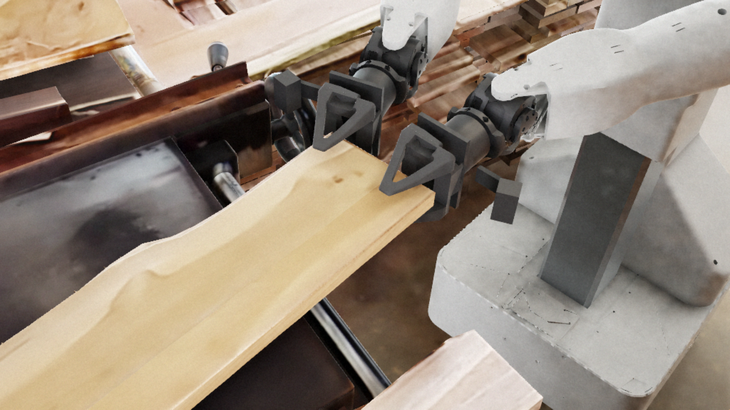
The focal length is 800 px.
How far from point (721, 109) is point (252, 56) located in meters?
1.701

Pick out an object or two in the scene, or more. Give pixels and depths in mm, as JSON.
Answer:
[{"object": "reddish-brown fence rail", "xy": [120, 133], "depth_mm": 894}, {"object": "grey lever handle", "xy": [214, 51], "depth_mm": 1119}]

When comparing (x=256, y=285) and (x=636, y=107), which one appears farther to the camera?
(x=636, y=107)

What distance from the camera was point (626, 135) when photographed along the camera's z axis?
129.1 centimetres

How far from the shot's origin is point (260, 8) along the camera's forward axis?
146.8cm

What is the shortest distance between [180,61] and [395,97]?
1.746 ft

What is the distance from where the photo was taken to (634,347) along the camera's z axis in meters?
1.542

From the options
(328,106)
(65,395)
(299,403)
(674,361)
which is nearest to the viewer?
(65,395)

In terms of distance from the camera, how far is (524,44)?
173.0 cm

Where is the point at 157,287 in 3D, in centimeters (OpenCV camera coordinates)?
(-18.9, 7.6, 73.0)

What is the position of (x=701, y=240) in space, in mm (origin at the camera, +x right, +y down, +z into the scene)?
(649, 70, 1542)

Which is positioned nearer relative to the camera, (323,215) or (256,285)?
(256,285)

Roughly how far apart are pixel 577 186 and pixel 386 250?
67.4cm

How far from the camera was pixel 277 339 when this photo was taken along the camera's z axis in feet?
2.464

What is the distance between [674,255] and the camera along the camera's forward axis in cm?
157.6

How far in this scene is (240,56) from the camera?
136.5 centimetres

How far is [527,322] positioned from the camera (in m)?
1.575

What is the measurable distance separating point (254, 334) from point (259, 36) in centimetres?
82.2
